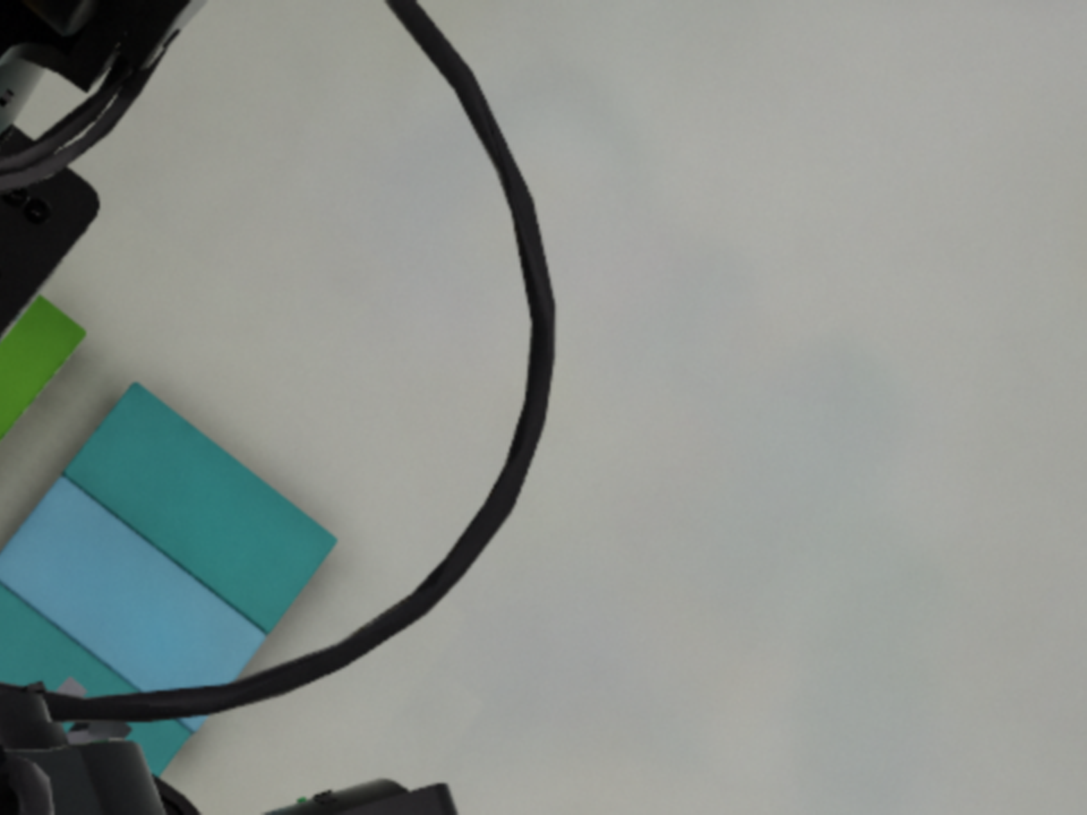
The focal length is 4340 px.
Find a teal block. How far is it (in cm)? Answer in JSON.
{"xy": [191, 515], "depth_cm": 103.6}
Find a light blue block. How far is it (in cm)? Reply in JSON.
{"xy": [62, 553], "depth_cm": 102.3}
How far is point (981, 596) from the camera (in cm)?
111.2
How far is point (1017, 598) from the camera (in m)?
1.115
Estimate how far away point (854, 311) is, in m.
1.129
